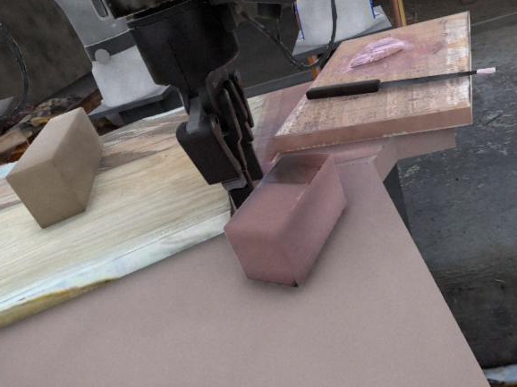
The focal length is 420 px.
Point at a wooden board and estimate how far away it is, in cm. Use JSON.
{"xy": [296, 132], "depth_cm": 45.8}
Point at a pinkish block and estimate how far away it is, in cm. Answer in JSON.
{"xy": [288, 206], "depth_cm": 27.6}
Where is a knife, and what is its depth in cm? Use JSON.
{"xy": [377, 82], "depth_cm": 48.1}
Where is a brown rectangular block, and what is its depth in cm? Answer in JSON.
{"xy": [62, 166], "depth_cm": 44.0}
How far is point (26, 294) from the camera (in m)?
0.35
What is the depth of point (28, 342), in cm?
32.3
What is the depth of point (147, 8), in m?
0.28
